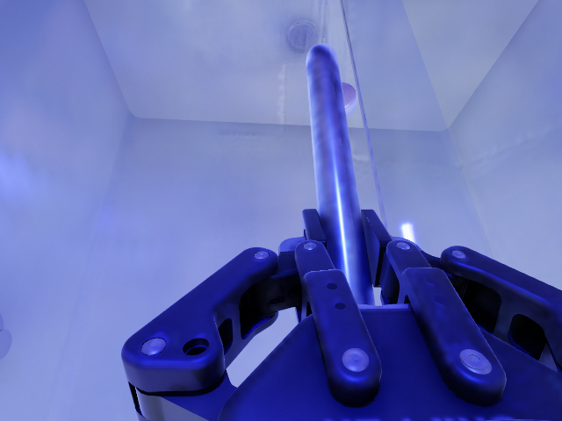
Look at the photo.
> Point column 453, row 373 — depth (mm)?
The camera is 70 millimetres from point column 453, row 373.
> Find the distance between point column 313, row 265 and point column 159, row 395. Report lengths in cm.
Just about 5.7 centimetres.
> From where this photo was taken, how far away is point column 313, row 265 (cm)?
Somewhere near 11.3 centimetres.
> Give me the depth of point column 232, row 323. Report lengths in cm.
Its depth is about 10.4 centimetres.
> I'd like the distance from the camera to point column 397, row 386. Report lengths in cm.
About 7.3 centimetres.
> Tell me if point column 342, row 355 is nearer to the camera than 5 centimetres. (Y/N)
N
